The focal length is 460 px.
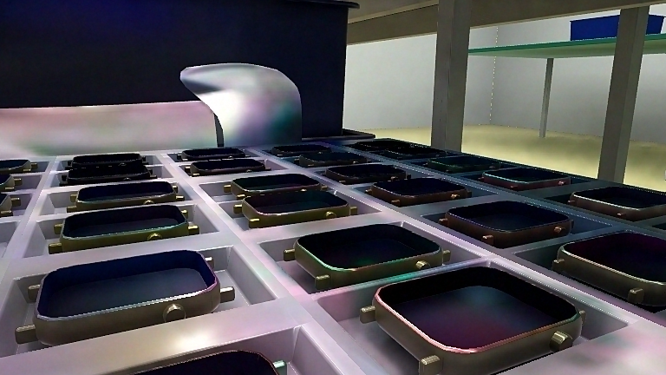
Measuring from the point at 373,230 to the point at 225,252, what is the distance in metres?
0.059

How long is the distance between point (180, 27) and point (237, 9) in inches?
2.56

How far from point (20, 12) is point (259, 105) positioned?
23.6 centimetres

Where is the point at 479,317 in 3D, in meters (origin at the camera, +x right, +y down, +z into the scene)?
(0.040, 0.035, 0.127)

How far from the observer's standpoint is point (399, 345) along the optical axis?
12.3 centimetres

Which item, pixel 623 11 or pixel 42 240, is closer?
pixel 42 240

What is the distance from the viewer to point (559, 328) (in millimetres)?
112

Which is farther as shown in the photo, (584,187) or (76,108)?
(76,108)

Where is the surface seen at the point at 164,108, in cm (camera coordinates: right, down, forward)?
(-15.0, -7.0, 41.1)

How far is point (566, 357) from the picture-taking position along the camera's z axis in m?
0.103

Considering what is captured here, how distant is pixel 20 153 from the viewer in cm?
36.1

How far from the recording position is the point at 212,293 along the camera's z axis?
0.129 metres

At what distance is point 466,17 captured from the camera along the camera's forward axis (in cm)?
78.1

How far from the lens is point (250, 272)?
149 mm

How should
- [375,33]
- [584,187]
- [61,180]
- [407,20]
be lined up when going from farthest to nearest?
[375,33]
[407,20]
[61,180]
[584,187]

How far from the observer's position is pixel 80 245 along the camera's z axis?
16.9 cm

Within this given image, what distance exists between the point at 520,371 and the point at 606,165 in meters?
1.143
